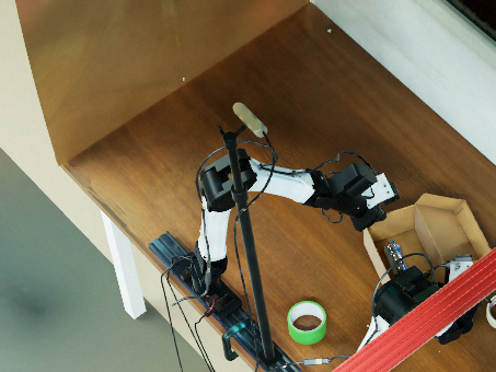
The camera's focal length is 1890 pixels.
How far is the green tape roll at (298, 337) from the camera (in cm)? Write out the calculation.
Actual span ≈ 10.2 cm
Edges: (307, 301), (307, 344)
Apparent span = 344 − 301 = 43 px
Distance from the camera = focal length × actual span / apparent span = 1890 × 10.2 / 43 = 448.3 cm
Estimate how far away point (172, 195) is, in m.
4.726
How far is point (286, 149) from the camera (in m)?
4.775
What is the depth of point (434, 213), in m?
4.537
